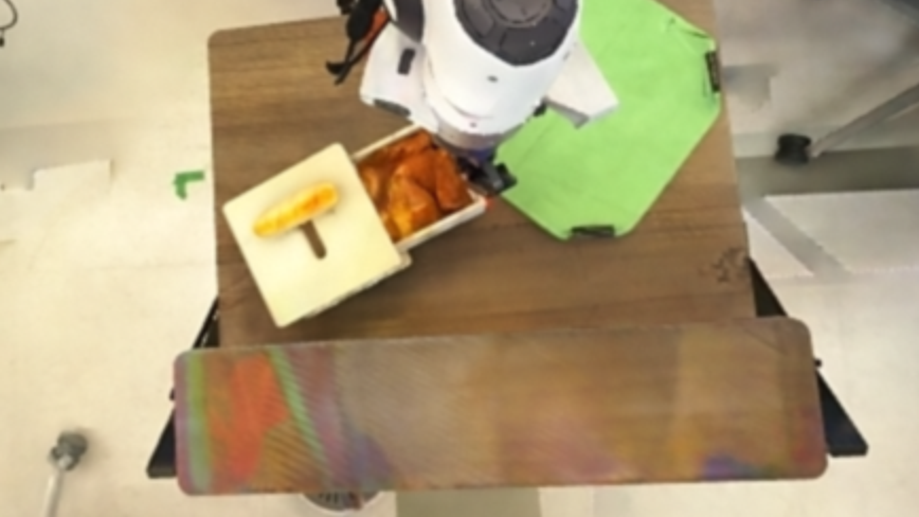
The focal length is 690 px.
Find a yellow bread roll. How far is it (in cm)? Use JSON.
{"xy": [295, 212], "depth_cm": 71.7}
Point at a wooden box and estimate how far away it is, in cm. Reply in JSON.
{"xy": [299, 257], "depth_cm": 73.3}
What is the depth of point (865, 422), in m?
1.368
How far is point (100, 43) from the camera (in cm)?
171.6
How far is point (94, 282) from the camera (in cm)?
163.3
